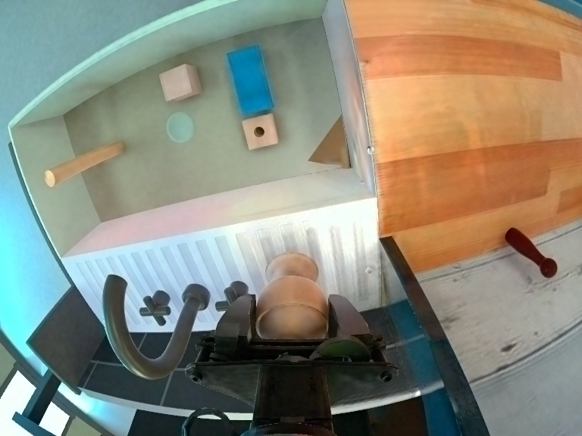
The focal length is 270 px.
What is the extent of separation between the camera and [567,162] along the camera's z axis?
0.567 ft

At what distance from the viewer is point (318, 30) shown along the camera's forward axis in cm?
21.6

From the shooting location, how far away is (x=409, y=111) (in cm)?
16.6

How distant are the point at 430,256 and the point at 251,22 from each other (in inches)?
10.41

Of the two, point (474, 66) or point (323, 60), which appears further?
point (323, 60)

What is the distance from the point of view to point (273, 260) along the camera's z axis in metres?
0.201

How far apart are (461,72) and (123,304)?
0.898 feet

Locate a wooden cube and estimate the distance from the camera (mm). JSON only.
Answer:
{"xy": [177, 88], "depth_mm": 213}

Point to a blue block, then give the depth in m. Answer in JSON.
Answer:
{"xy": [245, 77], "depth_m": 0.211}

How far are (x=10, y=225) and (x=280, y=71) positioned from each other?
5.043ft

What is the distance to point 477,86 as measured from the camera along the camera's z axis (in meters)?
0.153

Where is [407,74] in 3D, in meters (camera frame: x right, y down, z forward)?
(0.080, -0.099, 0.154)

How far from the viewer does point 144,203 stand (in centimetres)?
29.5

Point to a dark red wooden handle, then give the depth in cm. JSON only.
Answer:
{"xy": [511, 235], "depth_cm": 19.9}

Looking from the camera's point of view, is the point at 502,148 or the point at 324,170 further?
the point at 324,170

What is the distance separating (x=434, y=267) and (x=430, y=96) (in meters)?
0.153

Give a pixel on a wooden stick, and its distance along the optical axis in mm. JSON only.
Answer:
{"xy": [64, 169], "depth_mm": 170}

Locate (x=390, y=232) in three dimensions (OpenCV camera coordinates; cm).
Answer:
(8.1, 1.1, 20.7)

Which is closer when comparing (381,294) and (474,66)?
(474,66)

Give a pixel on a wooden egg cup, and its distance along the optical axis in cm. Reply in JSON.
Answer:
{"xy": [293, 278], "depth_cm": 16.9}

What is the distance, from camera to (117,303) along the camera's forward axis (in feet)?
0.399

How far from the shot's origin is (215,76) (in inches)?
9.27

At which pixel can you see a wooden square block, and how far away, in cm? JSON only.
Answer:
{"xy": [252, 124], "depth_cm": 24.4}
